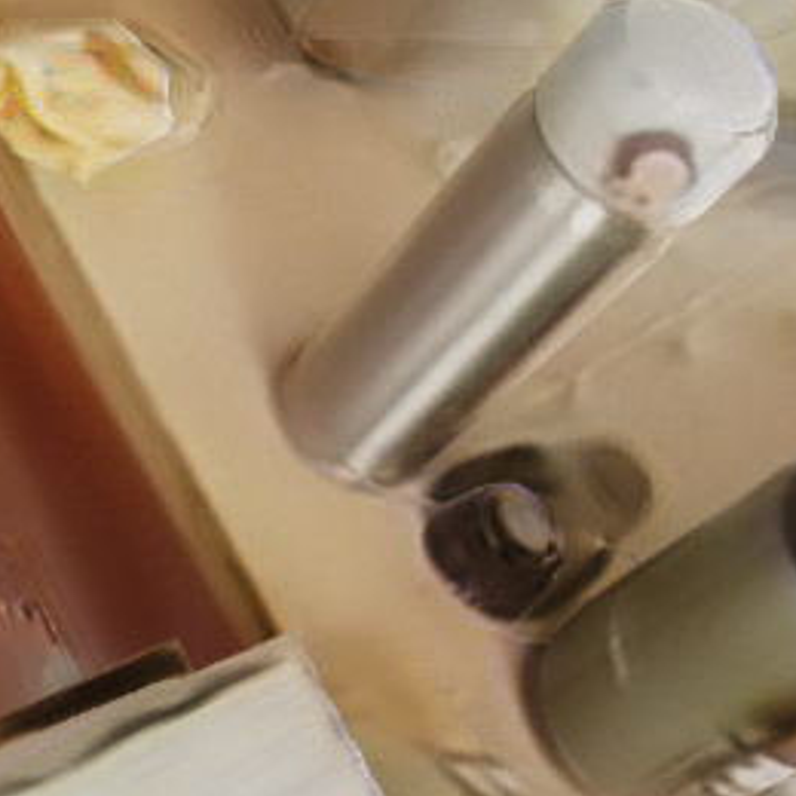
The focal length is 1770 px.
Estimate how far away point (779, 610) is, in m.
0.533
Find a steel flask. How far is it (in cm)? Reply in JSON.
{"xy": [521, 280], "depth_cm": 55.6}
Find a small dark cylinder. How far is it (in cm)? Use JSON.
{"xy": [521, 540], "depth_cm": 63.6}
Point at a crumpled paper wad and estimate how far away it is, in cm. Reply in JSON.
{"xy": [56, 75], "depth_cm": 66.1}
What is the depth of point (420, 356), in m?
0.597
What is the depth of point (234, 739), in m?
0.515
